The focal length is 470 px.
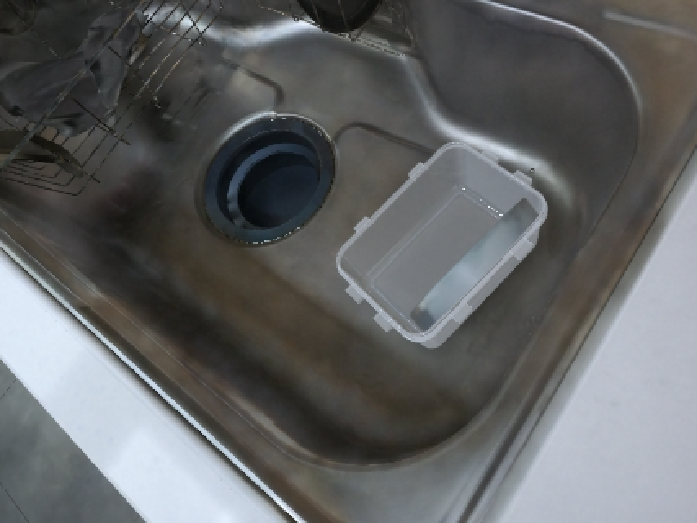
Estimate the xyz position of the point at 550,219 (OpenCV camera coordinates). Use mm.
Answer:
(210, -43, 480)

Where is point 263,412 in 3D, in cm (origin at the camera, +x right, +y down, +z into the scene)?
(-6.1, 10.8, 34.1)

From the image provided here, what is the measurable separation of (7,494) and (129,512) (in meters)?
0.394

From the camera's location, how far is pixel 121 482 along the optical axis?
30.7cm

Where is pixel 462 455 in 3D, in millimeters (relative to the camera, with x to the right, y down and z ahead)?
(66, 112, 270)

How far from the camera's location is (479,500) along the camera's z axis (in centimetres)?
25.1

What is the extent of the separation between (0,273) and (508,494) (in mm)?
418

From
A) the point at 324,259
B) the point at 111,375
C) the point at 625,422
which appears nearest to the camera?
the point at 625,422

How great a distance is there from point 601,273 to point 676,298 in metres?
0.040

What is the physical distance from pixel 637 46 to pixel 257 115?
472 mm

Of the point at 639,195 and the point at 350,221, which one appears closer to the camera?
the point at 639,195

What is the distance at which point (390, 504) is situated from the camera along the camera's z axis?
0.271 meters

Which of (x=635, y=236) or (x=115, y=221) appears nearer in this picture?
(x=635, y=236)

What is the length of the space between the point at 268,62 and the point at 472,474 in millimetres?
611

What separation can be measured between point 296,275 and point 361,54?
31.7cm

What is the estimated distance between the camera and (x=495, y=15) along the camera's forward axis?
389 mm

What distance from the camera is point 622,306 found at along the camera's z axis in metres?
0.258

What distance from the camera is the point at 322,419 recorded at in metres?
0.438

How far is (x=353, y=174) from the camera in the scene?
580 millimetres

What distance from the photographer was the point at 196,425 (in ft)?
1.022

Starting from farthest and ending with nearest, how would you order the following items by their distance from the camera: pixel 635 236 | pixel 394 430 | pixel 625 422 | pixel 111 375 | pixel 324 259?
pixel 324 259 > pixel 394 430 > pixel 111 375 > pixel 635 236 > pixel 625 422

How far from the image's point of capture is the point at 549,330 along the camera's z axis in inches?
11.00

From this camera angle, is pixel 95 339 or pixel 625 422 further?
pixel 95 339
